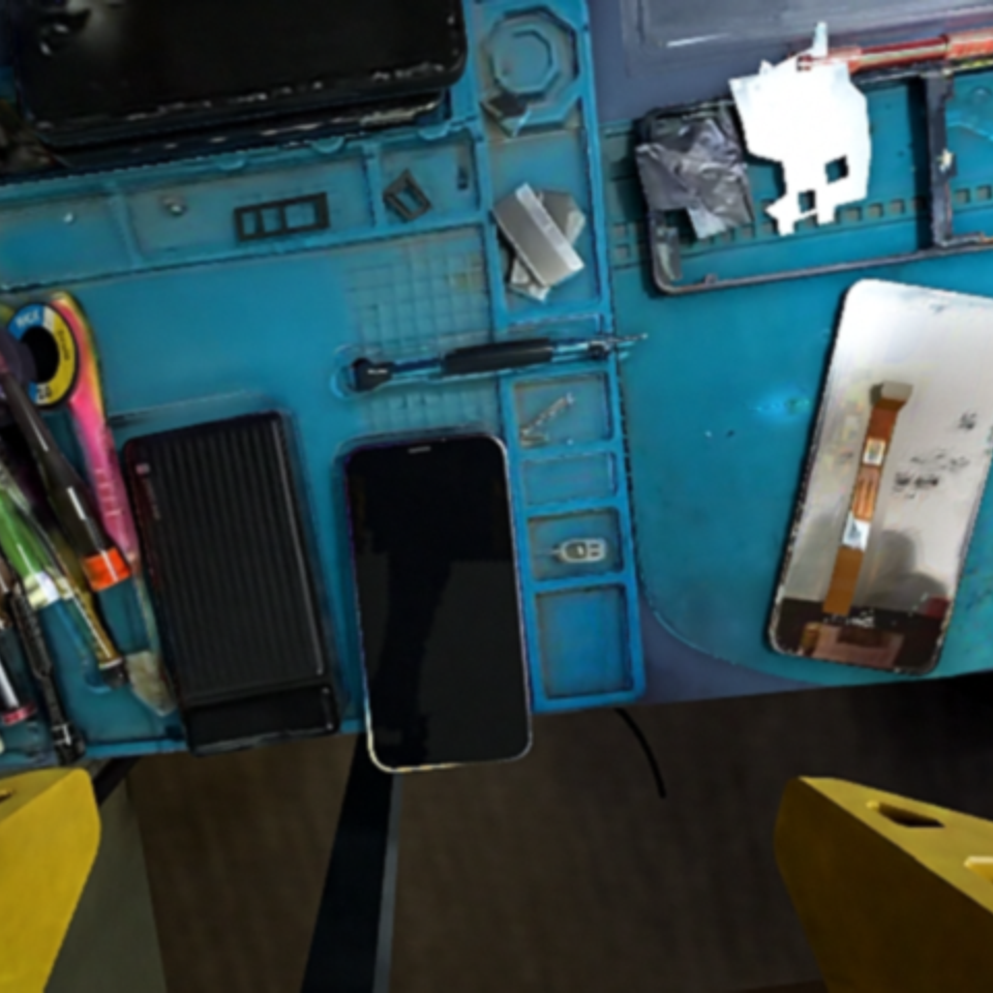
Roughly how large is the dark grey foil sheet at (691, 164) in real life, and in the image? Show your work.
Actual size ≈ 4.7 cm
Edge pixels: (679, 115), (709, 235)
Size in pixels = √((709 - 679)² + (235 - 115)²) = 124 px
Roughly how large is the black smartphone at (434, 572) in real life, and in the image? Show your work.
Actual size ≈ 14.0 cm
Edge pixels: (422, 438), (453, 765)
Size in pixels = √((453 - 422)² + (765 - 438)²) = 328 px
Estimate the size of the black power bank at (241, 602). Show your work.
Actual size ≈ 13.2 cm
Edge pixels: (204, 422), (272, 746)
Size in pixels = √((272 - 204)² + (746 - 422)²) = 331 px
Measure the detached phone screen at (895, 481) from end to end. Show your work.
Actual size ≈ 15.6 cm
Edge pixels: (853, 665), (940, 290)
Size in pixels = √((940 - 853)² + (665 - 290)²) = 385 px
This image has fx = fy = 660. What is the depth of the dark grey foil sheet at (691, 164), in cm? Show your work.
Depth = focal length · actual size / size in pixels = 660 · 4.7 / 124 = 25.0 cm
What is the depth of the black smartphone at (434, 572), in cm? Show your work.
Depth = focal length · actual size / size in pixels = 660 · 14.0 / 328 = 28.2 cm
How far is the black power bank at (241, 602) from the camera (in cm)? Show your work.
Depth = focal length · actual size / size in pixels = 660 · 13.2 / 331 = 26.3 cm
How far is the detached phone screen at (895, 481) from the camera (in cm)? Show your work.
Depth = focal length · actual size / size in pixels = 660 · 15.6 / 385 = 26.7 cm
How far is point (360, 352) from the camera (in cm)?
27.4
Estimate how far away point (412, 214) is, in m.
0.264
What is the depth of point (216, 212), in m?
0.269
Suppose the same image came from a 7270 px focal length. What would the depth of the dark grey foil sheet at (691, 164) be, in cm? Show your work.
Depth = focal length · actual size / size in pixels = 7270 · 4.7 / 124 = 275.6 cm
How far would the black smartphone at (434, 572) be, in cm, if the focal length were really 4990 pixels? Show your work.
Depth = focal length · actual size / size in pixels = 4990 · 14.0 / 328 = 213.0 cm
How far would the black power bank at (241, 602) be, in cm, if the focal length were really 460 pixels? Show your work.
Depth = focal length · actual size / size in pixels = 460 · 13.2 / 331 = 18.3 cm
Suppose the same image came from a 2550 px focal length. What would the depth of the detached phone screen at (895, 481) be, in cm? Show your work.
Depth = focal length · actual size / size in pixels = 2550 · 15.6 / 385 = 103.3 cm
